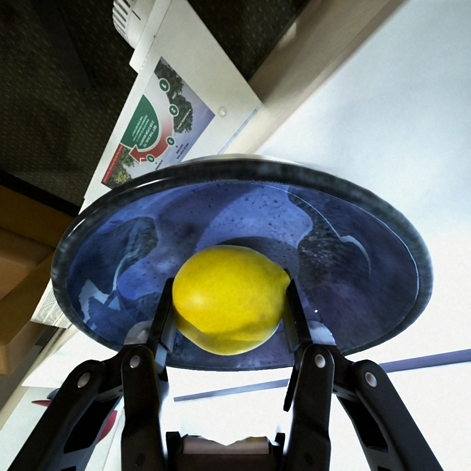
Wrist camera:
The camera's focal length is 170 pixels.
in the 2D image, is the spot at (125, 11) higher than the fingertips Yes.
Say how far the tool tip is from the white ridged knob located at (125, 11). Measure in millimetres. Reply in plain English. The distance from the fingertips to the white ridged knob located at (125, 11) is 285 mm.
